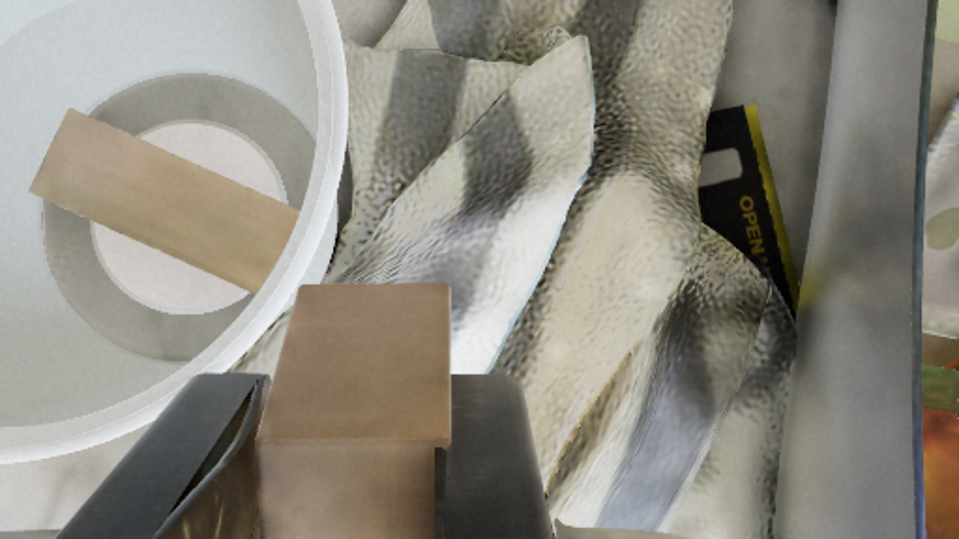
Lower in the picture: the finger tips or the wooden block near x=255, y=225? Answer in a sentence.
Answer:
The finger tips are lower in the picture.
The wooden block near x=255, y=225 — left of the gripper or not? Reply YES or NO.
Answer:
YES
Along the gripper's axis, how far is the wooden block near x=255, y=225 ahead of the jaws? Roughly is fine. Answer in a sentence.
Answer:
Along the gripper's pointing direction, the wooden block near x=255, y=225 lies ahead of the fingertips by 0.21 m.
